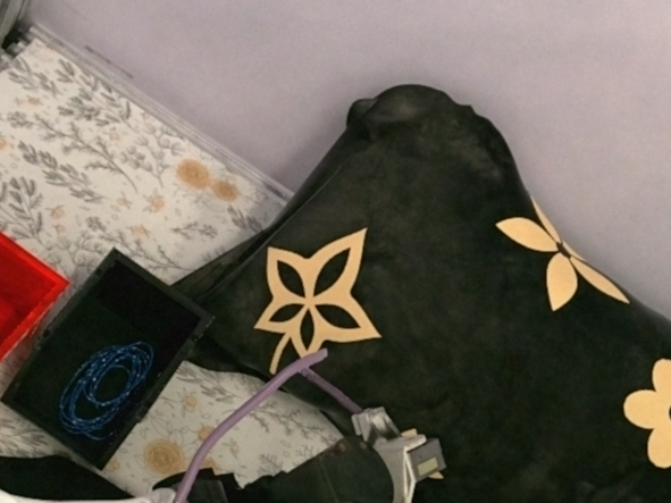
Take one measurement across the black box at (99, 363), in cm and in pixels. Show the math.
True size ≈ 18.2 cm
Edge pixels: (49, 436), (160, 278)
Apparent size = √((160 - 49)² + (436 - 278)²) = 193 px
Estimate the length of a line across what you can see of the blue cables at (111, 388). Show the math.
True size ≈ 6.4 cm
Edge pixels: (77, 371), (137, 401)
Apparent size = √((137 - 77)² + (401 - 371)²) = 67 px
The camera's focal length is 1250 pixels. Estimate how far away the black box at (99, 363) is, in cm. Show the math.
Distance from the camera = focal length × true size / apparent size = 1250 × 18.2 / 193 = 117.9 cm
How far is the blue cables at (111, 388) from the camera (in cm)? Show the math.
Distance from the camera = focal length × true size / apparent size = 1250 × 6.4 / 67 = 119.4 cm
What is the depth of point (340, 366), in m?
1.21
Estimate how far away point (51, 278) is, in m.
1.16
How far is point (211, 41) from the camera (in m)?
1.38
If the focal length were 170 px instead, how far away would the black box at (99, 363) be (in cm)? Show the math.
Distance from the camera = focal length × true size / apparent size = 170 × 18.2 / 193 = 16.0 cm
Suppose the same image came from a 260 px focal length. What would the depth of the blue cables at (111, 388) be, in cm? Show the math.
Distance from the camera = focal length × true size / apparent size = 260 × 6.4 / 67 = 24.8 cm
